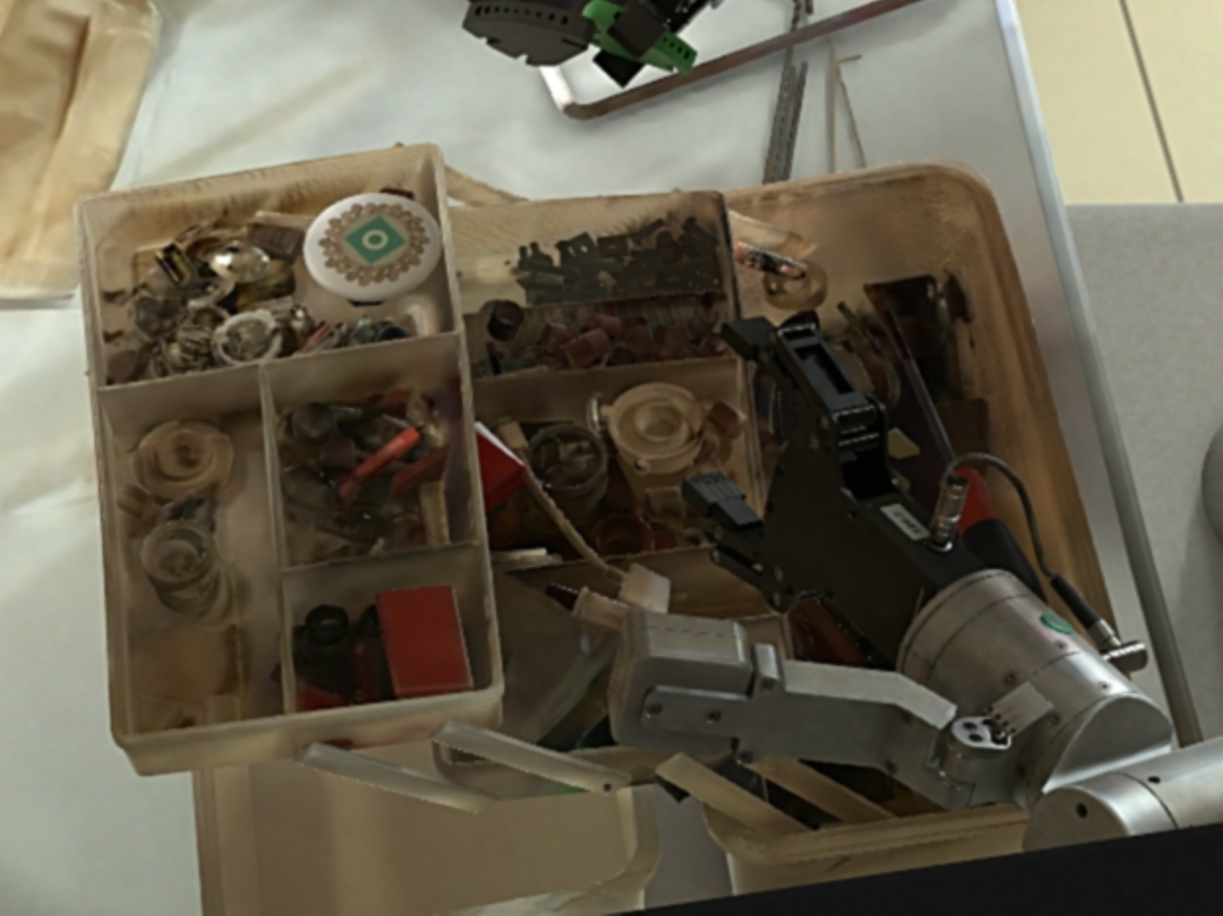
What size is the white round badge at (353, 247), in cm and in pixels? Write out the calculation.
Actual size: about 5.9 cm
Opposite edges: (303, 247), (440, 247)
Size in the image = 440 - 303 = 137 px
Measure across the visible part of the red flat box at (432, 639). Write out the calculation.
Actual size: about 3.0 cm
Opposite edges: (386, 649), (462, 634)
Size in the image = sqrt((462 - 386)^2 + (649 - 634)^2) = 77 px
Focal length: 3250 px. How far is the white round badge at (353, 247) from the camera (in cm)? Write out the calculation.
Distance from the camera = focal length * actual size / size in the image = 3250 * 5.9 / 137 = 140.0 cm
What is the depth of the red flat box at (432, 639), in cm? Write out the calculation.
Distance from the camera = focal length * actual size / size in the image = 3250 * 3.0 / 77 = 126.6 cm
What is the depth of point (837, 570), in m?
1.183
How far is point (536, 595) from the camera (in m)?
1.334
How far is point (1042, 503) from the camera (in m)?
1.440
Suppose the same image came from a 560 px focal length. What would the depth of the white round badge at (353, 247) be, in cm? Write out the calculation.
Distance from the camera = focal length * actual size / size in the image = 560 * 5.9 / 137 = 24.1 cm
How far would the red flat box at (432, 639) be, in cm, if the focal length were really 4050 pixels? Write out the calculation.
Distance from the camera = focal length * actual size / size in the image = 4050 * 3.0 / 77 = 157.8 cm
